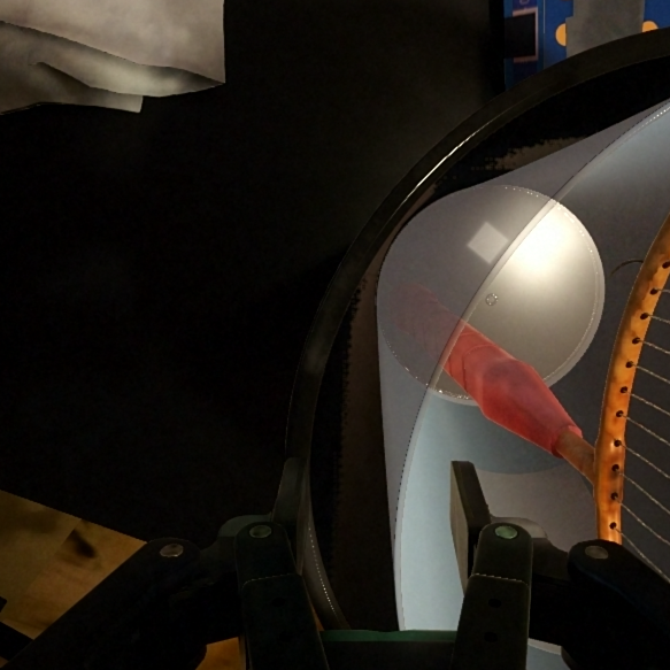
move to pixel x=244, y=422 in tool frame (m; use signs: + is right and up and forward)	[-0.094, -0.096, 0.284]
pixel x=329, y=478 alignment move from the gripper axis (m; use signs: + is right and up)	[-0.018, -0.023]
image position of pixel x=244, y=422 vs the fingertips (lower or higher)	higher
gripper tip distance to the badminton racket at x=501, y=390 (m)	0.091
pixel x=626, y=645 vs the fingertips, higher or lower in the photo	lower
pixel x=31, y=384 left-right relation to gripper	left
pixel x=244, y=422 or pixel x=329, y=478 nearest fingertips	pixel x=329, y=478
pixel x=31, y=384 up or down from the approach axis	down
